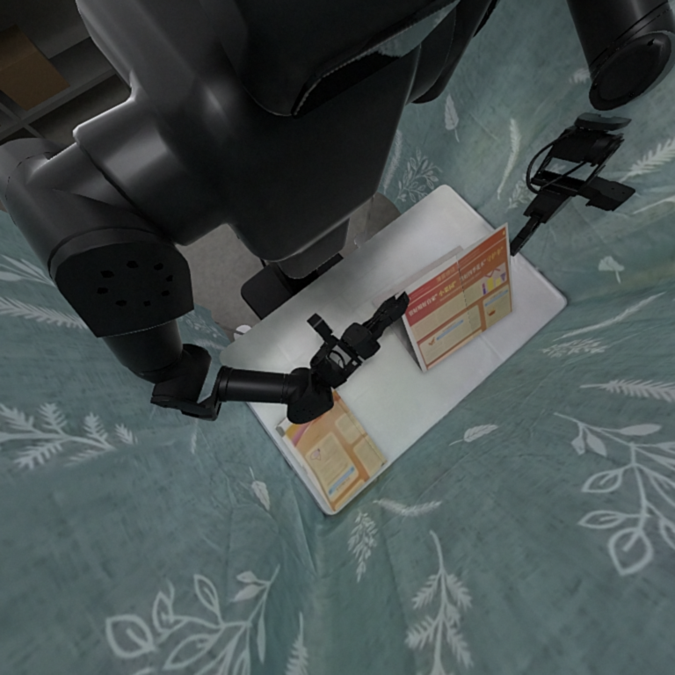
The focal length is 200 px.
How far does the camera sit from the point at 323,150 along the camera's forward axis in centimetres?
20.2

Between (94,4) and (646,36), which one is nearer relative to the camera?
(94,4)

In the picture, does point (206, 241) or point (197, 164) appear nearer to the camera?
point (197, 164)

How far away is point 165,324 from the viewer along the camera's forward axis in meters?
0.279

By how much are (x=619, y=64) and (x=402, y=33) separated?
0.515 meters

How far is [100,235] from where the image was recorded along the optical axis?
0.142 meters

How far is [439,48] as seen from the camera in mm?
221

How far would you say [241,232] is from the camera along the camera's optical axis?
252 millimetres

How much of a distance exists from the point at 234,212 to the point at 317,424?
526 mm

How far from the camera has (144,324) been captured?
20.8 cm

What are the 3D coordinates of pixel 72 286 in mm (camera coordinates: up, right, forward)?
(37, -196, 149)

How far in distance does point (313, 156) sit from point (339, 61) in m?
0.112

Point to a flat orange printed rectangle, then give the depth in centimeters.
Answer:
[331, 443], 56.4 centimeters

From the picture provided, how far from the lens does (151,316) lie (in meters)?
0.207

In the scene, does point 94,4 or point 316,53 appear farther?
point 94,4

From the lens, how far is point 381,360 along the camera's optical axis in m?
0.616

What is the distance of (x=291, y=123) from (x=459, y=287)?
52.2cm

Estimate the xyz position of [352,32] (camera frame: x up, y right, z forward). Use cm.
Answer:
(14.2, 0.7, 9.4)

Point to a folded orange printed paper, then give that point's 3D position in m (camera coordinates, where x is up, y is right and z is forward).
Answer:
(469, 279), at (0.154, 0.355, 0.540)
